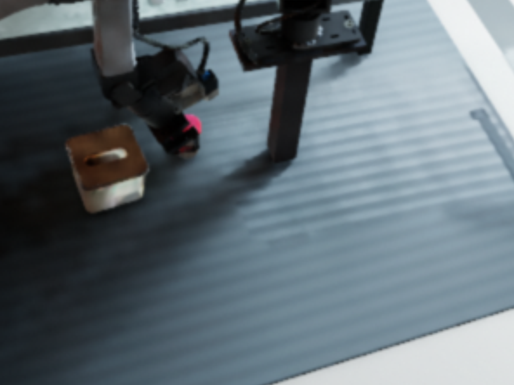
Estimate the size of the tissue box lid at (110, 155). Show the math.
True size ≈ 11.9 cm
Edge pixels: (73, 166), (140, 147)
Apparent size = √((140 − 73)² + (166 − 147)²) = 70 px
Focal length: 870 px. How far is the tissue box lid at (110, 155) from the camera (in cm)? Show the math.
Distance from the camera = focal length × true size / apparent size = 870 × 11.9 / 70 = 147.9 cm
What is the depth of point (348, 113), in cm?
173.9
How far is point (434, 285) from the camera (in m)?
1.51
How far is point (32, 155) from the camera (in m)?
1.60
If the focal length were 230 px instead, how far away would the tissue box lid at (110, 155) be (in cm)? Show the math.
Distance from the camera = focal length × true size / apparent size = 230 × 11.9 / 70 = 39.1 cm
